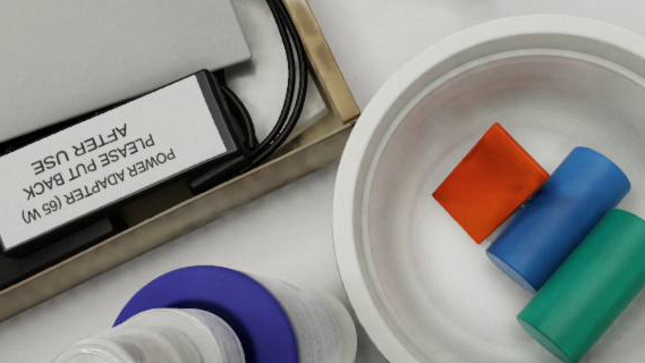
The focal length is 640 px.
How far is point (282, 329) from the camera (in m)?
0.16
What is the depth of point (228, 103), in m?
0.29
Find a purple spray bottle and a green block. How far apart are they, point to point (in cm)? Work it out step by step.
Purple spray bottle: pixel (299, 337), depth ~ 16.6 cm
Green block: pixel (613, 247), depth ~ 24.7 cm
Gap across the image ~ 11.5 cm
Depth gap = 24.7 - 16.6 = 8.1 cm
Distance = sqrt(gap across the image**2 + depth gap**2) = sqrt(11.5**2 + 8.1**2) = 14.1 cm
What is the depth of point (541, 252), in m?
0.26
